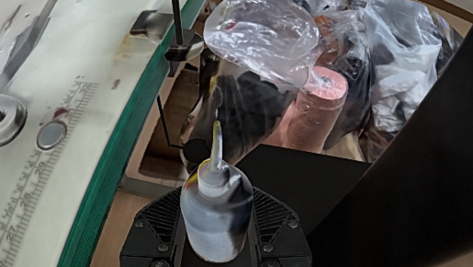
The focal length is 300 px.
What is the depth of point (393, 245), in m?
0.243
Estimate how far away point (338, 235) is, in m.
0.404
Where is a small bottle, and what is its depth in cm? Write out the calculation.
Position in the image: (207, 191)
Edges: (183, 185), (253, 200)
Size in the image = √((253 - 183)² + (200 - 185)²) = 72 px
Physical size ≈ 3.7 cm
Distance = focal length × physical size / size in the image = 300 × 3.7 / 72 = 15.4 cm
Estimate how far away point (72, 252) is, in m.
0.167
